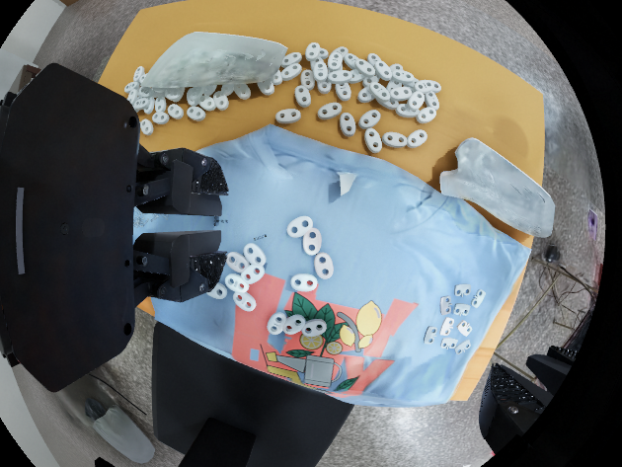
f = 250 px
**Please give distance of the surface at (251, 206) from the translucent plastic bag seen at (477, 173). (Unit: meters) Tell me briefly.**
Looks like 0.194 m.

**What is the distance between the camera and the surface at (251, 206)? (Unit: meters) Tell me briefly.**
Depth: 0.211 m.

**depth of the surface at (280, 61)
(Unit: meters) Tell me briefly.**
Estimated at 0.183 m.

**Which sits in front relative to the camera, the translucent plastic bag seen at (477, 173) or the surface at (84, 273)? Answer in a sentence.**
Pretty sure it's the surface at (84, 273).

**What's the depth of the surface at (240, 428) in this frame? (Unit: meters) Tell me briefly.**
Estimated at 0.532 m.

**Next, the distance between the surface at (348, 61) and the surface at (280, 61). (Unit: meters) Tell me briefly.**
Estimated: 0.064 m.

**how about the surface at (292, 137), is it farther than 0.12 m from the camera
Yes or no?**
yes

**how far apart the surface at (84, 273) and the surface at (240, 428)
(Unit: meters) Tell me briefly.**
About 0.735 m apart.

